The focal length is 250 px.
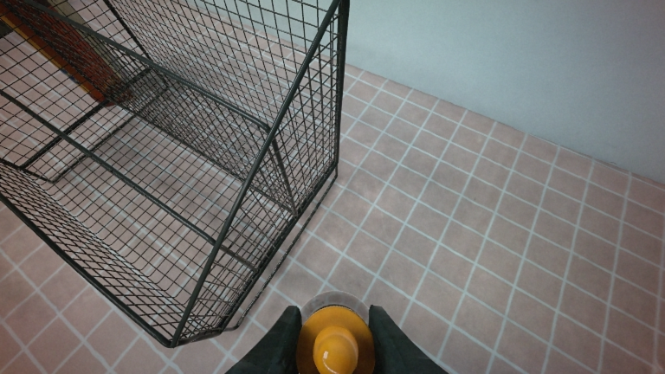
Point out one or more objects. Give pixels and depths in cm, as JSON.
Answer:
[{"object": "black wire rack", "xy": [339, 67], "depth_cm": 19.3}]

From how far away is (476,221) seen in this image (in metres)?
0.33

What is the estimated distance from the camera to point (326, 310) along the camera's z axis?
9.8 cm

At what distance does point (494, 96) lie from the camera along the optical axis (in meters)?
0.37

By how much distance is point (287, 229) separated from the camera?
281mm

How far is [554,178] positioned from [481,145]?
0.11 metres

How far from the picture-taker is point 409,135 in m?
0.39

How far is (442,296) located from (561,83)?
30.7 centimetres

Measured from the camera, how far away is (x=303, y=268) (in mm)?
304

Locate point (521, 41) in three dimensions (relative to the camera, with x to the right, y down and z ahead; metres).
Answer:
(0.230, -0.178, 0.302)

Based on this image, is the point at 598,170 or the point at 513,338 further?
the point at 598,170

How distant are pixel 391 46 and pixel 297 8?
0.582 ft

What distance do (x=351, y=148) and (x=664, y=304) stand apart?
410 millimetres

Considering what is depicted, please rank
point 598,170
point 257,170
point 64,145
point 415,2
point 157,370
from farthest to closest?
point 64,145, point 598,170, point 415,2, point 157,370, point 257,170

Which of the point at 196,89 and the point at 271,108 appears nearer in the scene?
the point at 196,89

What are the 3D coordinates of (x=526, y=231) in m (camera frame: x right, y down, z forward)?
(0.251, 0.058, 0.322)

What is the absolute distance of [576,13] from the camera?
0.853 ft

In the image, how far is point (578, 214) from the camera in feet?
1.09
